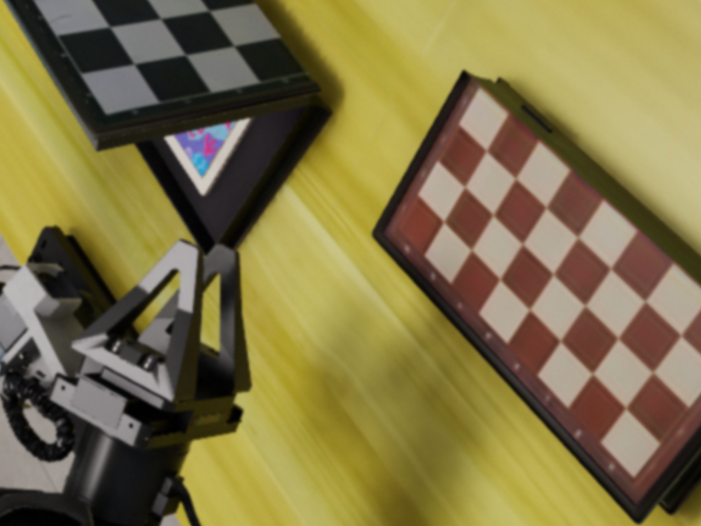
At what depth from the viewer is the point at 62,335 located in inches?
27.16

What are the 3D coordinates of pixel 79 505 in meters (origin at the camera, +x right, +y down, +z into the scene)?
(-0.139, 0.124, 0.632)

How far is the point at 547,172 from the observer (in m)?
0.677

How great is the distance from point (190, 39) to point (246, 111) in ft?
0.202

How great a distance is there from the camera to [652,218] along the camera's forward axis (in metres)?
0.665

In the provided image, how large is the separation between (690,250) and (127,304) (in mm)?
298

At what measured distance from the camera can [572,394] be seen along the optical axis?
670mm

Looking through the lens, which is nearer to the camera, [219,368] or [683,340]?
[683,340]

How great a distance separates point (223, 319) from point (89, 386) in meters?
0.086

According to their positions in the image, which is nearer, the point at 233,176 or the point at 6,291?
the point at 6,291

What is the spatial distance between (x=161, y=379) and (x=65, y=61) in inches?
9.65

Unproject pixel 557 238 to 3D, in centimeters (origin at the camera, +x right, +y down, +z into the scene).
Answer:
(11.3, -1.3, 67.3)

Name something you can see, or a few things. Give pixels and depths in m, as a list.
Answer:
- puzzle tray (219,166): 0.920 m

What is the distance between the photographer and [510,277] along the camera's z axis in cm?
69.7

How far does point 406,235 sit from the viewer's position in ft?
2.464

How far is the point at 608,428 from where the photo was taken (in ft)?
2.148

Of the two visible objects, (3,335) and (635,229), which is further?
(3,335)

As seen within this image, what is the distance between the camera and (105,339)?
2.100 ft
